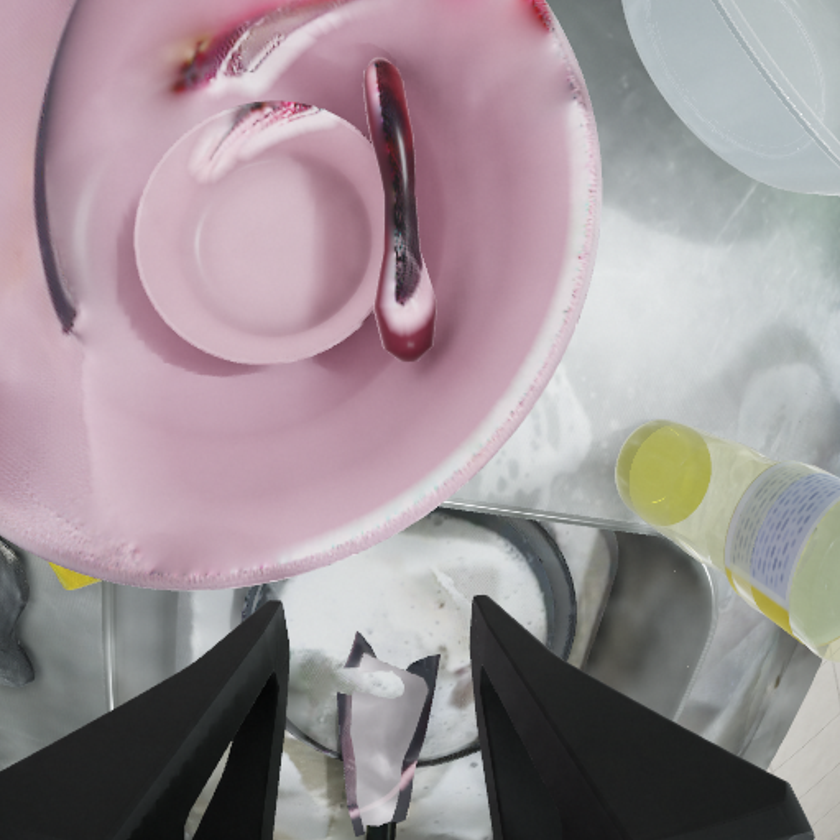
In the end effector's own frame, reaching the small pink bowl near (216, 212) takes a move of 0.088 metres to the left, 0.077 metres up and 0.223 metres forward.
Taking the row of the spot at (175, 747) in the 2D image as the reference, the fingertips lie above it.
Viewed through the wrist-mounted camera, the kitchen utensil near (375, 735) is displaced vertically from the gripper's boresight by 0.362 metres down.
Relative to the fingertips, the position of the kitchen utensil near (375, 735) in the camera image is lower.
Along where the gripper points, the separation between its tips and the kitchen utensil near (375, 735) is 0.249 metres.
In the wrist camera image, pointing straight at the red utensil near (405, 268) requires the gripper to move up.
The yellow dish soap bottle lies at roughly 0.191 metres from the camera.
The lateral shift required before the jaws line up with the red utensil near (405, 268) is 0.011 metres to the right.
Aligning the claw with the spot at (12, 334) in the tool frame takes 0.177 metres to the left and 0.032 metres up.
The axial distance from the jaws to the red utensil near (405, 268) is 0.155 metres.
